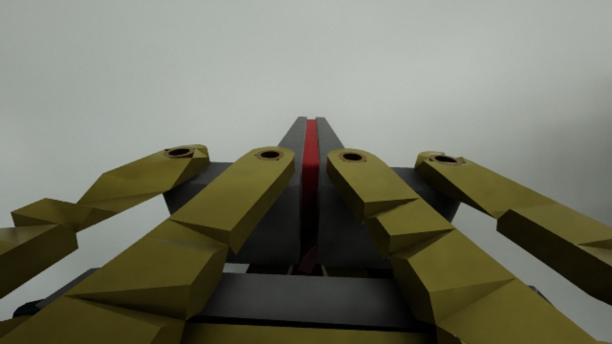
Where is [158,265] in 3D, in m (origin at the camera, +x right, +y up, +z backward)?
(-0.014, -0.009, -0.018)

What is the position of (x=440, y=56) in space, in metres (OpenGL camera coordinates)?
(0.092, 0.079, -0.135)

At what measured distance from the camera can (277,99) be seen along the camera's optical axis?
13.9 cm

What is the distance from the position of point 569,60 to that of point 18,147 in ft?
1.293

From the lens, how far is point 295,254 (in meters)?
0.049

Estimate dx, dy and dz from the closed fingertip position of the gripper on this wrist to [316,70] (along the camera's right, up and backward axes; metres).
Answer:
(0.004, 0.054, -0.032)

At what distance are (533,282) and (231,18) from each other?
287 millimetres

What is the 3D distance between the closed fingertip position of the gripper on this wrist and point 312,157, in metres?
0.050

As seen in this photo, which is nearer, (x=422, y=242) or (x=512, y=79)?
(x=422, y=242)

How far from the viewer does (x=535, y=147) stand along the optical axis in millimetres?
138

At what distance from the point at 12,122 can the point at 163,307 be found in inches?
9.56

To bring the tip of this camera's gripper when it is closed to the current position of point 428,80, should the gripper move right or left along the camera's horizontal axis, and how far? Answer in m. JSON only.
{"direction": "right", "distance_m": 0.082}

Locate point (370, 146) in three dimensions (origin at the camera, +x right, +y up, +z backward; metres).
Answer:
(0.046, 0.018, -0.140)

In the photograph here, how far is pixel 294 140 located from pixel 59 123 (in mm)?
192

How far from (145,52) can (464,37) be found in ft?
0.722

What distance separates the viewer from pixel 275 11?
135mm

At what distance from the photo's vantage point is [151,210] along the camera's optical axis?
14.6cm

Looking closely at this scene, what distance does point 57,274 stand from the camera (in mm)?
150

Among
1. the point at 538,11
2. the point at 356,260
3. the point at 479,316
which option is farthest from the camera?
the point at 538,11

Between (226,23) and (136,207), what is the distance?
0.148 metres

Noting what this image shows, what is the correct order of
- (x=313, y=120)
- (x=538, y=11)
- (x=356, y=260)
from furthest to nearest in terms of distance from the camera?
1. (x=538, y=11)
2. (x=313, y=120)
3. (x=356, y=260)

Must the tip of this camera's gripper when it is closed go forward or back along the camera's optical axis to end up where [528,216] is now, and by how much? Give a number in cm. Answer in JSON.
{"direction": "back", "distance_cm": 7.9}

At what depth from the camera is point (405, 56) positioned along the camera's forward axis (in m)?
0.135

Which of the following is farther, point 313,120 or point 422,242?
point 313,120

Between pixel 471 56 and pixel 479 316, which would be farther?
pixel 471 56

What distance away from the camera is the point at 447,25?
13.3cm

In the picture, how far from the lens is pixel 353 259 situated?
49 mm
